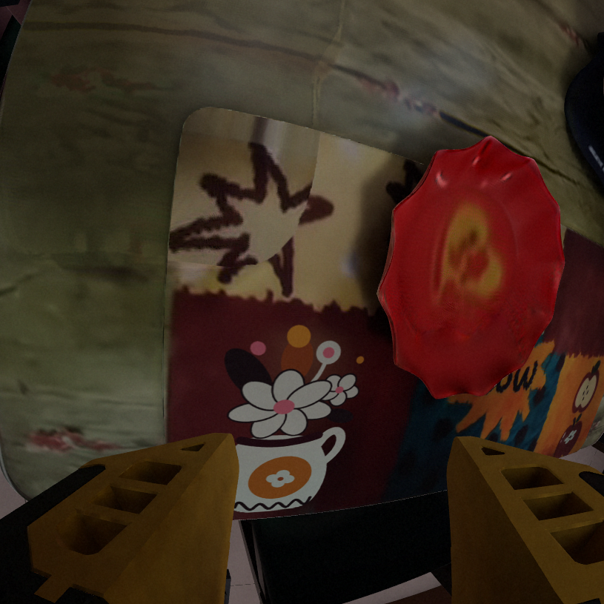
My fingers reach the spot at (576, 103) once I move 24.0 centimetres right, 14.1 centimetres up and 31.4 centimetres forward.
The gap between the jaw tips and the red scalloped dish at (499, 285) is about 27.7 centimetres.
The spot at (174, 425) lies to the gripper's left.
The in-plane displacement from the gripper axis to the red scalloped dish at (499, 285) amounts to 13.7 centimetres right and 4.2 centimetres down.
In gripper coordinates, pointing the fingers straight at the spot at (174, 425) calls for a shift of 11.2 centimetres left and 10.3 centimetres down.
